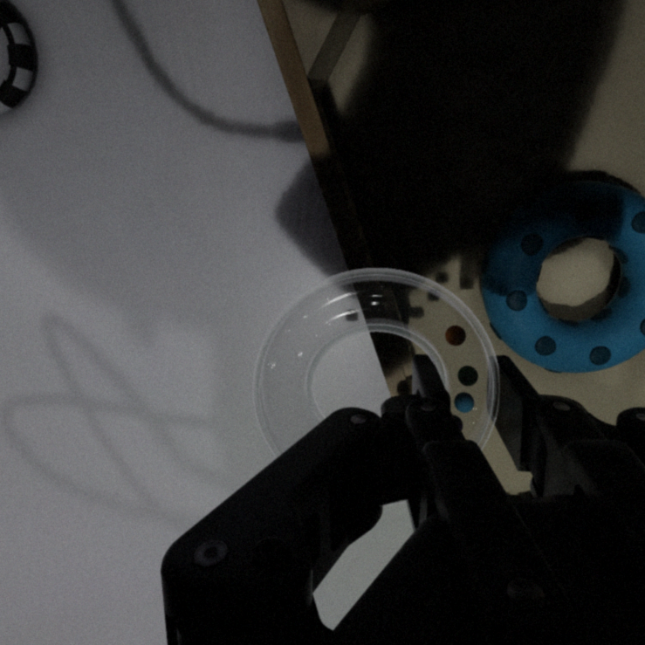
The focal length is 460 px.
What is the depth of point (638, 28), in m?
0.217
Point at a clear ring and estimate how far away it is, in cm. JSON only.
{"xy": [273, 376], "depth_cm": 14.4}
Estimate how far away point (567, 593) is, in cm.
6.9
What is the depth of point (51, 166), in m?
0.235
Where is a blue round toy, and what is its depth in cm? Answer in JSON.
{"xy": [529, 336], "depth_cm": 22.0}
